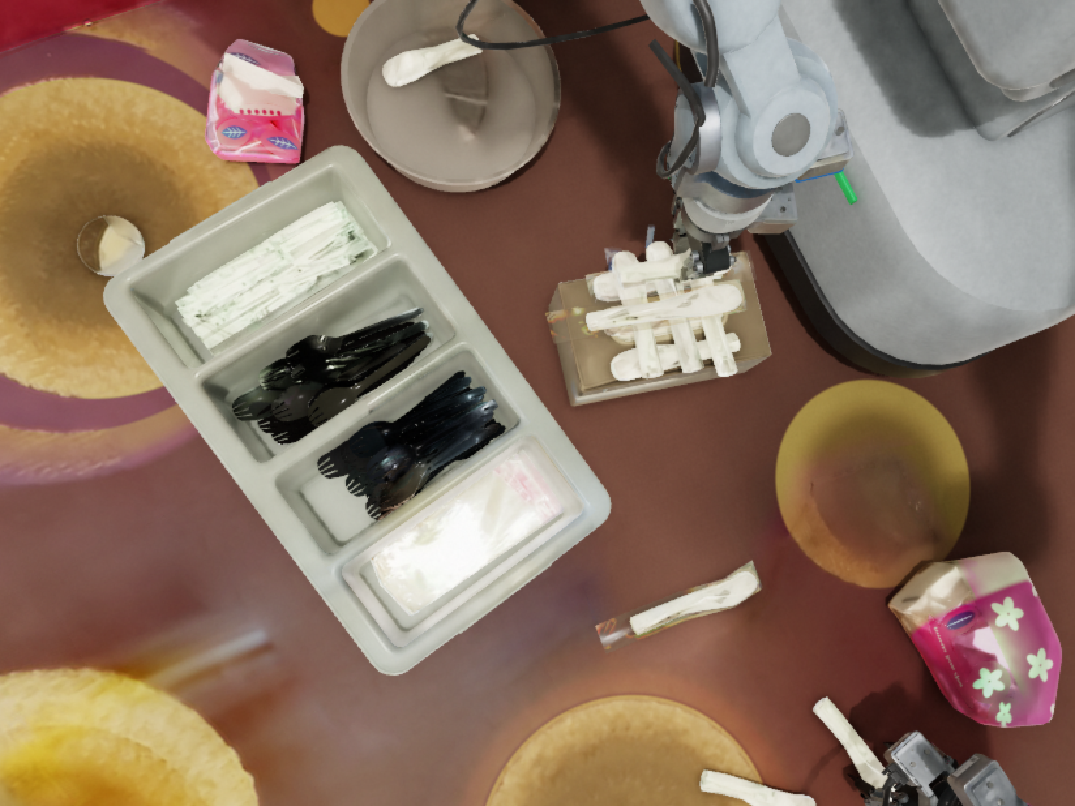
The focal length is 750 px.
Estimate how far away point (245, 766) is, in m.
0.839
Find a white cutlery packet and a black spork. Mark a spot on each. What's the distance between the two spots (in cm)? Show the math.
White cutlery packet: at (869, 768), depth ≈ 92.5 cm
Black spork: at (315, 346), depth ≈ 84.3 cm
Offset in the image plane ≈ 82.4 cm
Depth offset = 92.5 - 84.3 = 8.2 cm
Straight-line distance = √(offset in the image plane² + depth offset²) = √(82.4² + 8.2²) = 82.8 cm
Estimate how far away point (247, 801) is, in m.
0.836
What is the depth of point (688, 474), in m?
0.944
